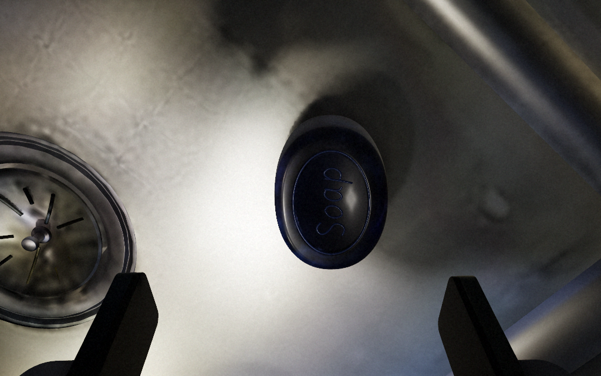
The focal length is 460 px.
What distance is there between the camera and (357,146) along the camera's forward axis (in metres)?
0.20

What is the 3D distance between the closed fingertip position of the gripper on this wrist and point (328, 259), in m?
0.09

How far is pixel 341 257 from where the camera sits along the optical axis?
8.88 inches

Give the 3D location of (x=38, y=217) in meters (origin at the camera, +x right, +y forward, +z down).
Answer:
(-0.153, 0.268, 0.017)

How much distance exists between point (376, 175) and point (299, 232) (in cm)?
4.6

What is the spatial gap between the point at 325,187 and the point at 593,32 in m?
0.12

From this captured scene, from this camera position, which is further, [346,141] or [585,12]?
[346,141]

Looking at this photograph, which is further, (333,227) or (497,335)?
(333,227)

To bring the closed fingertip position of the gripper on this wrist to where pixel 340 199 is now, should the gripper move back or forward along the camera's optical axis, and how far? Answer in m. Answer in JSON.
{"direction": "forward", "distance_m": 0.075}

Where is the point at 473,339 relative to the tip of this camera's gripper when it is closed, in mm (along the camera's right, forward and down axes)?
(42, -33, 13)

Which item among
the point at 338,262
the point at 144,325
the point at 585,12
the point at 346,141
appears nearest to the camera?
the point at 144,325

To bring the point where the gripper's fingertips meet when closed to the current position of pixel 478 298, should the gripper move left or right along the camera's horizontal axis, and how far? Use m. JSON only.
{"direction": "right", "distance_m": 0.046}

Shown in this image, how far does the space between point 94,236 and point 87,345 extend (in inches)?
6.84

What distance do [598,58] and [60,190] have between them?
26.6 centimetres

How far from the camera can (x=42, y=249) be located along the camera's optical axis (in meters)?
0.28

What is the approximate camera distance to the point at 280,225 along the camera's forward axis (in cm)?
22.1

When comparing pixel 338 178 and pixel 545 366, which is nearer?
pixel 545 366

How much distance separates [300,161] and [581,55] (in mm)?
125

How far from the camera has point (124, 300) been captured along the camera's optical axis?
0.12 metres

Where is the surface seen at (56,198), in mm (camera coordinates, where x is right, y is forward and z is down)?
(-137, 259, 6)

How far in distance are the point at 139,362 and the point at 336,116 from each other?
0.14 metres

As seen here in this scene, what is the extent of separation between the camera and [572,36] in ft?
0.61

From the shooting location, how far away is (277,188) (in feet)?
0.70

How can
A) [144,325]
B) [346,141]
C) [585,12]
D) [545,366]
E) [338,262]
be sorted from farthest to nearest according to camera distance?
[338,262] > [346,141] > [585,12] > [144,325] > [545,366]

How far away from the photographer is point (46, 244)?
0.27m

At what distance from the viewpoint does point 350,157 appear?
0.678 ft

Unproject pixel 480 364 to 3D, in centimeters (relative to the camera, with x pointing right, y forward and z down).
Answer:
(4.1, 10.5, 4.0)
